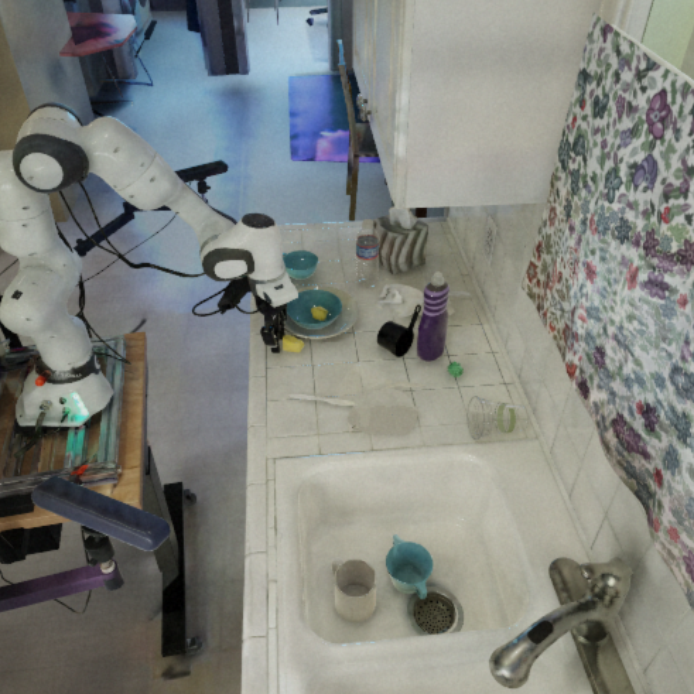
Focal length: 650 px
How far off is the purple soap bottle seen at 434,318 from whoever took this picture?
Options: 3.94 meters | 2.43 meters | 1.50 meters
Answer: 1.50 meters
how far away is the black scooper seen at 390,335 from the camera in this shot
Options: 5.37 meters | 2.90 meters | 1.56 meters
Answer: 1.56 meters
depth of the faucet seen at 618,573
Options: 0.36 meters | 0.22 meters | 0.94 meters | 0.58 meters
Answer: 0.94 meters
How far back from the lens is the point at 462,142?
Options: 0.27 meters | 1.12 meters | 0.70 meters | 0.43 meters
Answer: 1.12 meters
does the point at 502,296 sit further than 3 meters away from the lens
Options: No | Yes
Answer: No
